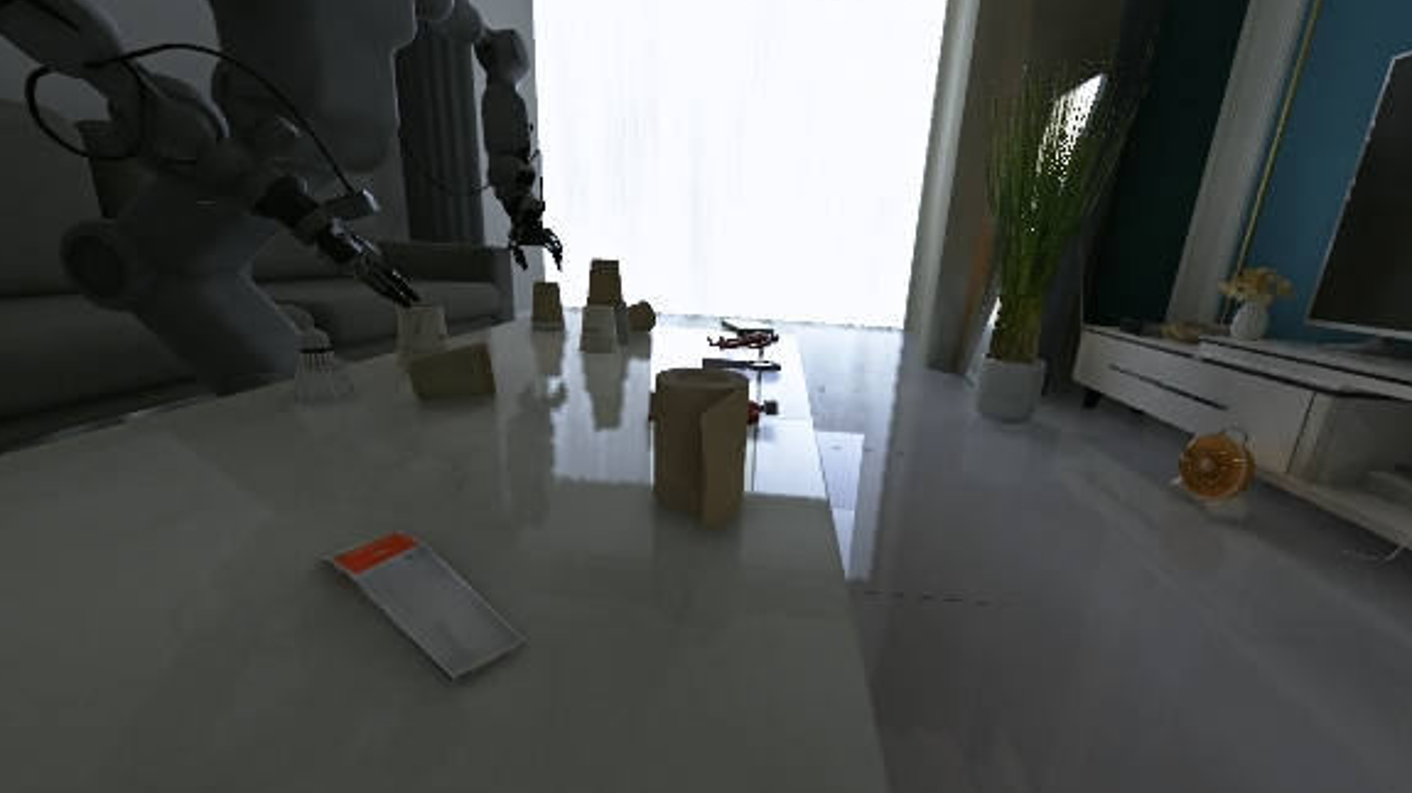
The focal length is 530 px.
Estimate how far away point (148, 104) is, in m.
0.562
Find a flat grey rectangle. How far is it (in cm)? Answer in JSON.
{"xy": [413, 607], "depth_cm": 27.8}
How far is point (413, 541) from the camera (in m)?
0.333
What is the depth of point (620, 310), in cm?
103.6
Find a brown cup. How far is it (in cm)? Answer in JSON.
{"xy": [448, 379], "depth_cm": 62.7}
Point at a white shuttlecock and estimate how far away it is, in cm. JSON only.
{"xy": [322, 386], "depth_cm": 61.6}
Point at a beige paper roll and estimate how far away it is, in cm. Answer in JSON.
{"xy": [688, 411], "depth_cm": 38.5}
